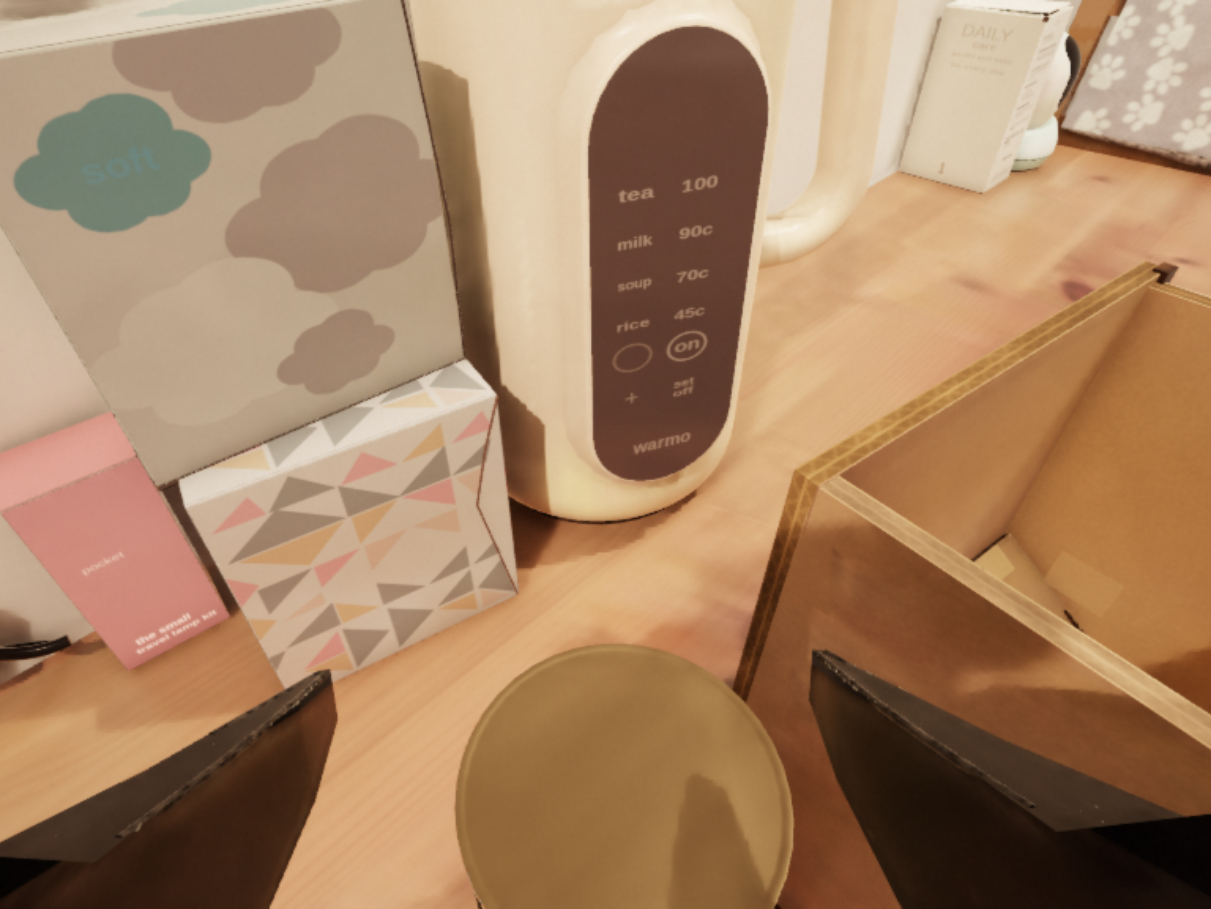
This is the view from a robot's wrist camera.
Input: What's the z-distance of the patterned box at (421, 499) from the camera in centimeters? Reply in plain English.
Output: Maybe 27.3 centimetres.
Input: Distance of the white printed carton at (981, 57) from the lens in centimeters? Reply in plain English.
Output: That's 61.8 centimetres.
Input: In the actual world, the white printed carton at (981, 57) is how far from the grey tissue box at (166, 256) in centimeters? Reply in plain English.
Output: It comes to 70.1 centimetres.
Input: Do you know how wide the patterned box at (421, 499) is in centimeters? Reply in plain English.
Output: My estimate is 10.9 centimetres.
